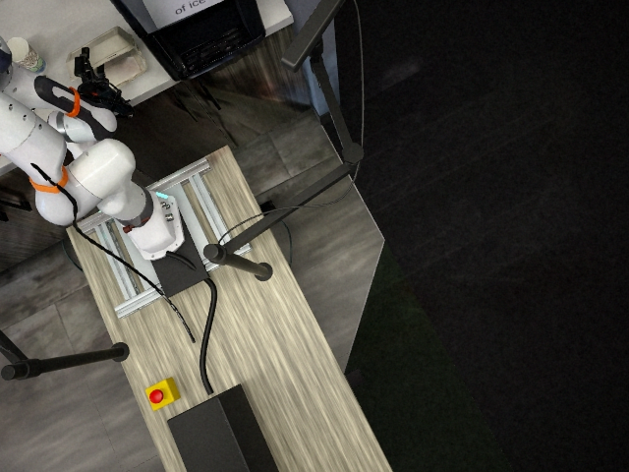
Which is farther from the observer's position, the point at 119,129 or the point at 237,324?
the point at 119,129

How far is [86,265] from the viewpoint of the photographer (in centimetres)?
148.6

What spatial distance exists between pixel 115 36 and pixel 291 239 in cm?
119.1

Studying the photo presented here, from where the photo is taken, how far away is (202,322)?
142.0cm

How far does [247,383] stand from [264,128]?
1341 mm

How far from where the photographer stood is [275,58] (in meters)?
1.78

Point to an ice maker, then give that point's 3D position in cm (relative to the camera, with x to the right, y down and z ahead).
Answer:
(204, 43), at (-37.1, -64.8, 154.3)

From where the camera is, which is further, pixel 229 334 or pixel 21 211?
pixel 21 211

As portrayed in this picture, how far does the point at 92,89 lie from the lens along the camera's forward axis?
137.4 centimetres

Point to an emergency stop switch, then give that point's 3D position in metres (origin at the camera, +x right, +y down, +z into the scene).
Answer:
(160, 395), at (-0.442, 0.459, 1.315)

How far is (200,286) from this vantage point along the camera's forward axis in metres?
1.44

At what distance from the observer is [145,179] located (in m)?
2.18

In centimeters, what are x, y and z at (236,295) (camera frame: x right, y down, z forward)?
(-24.4, 18.6, 142.4)

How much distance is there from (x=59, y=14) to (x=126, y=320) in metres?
1.12

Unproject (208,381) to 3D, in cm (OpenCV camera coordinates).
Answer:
(-31.9, 43.8, 137.9)

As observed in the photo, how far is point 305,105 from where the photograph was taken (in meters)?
2.27

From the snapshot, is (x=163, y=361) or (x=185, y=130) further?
(x=185, y=130)

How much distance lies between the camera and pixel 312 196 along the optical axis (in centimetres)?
96.5

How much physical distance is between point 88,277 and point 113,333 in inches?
7.89
